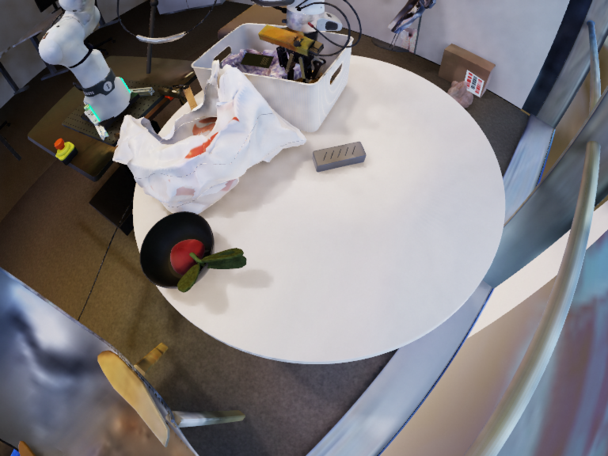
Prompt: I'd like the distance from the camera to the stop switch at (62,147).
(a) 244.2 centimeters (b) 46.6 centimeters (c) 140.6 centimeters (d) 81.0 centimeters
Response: d

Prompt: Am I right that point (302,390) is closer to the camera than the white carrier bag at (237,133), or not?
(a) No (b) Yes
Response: a

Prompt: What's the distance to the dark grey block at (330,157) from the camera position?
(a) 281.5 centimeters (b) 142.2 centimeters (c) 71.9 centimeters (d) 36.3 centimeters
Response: c

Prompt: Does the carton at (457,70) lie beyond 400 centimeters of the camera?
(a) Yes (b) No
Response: b

